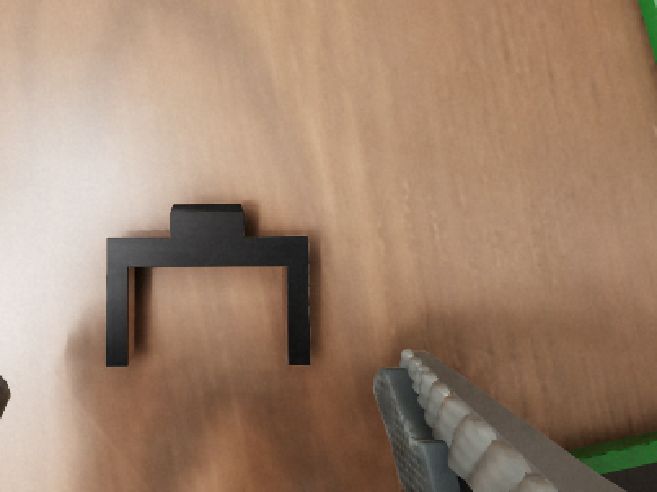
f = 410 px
- Check which of the black bracket seen at (202,227) and the spot at (454,417) is farther from the camera.
- the black bracket seen at (202,227)
- Could you estimate how far the spot at (410,259) is from the camera? Say it as you would aloud.
- five inches
- ok so the spot at (356,59) and the spot at (66,279), which one is further away from the camera in this shot
- the spot at (356,59)
- For this image, determine the depth of the spot at (338,476). Say it as you would aloud.
- five inches
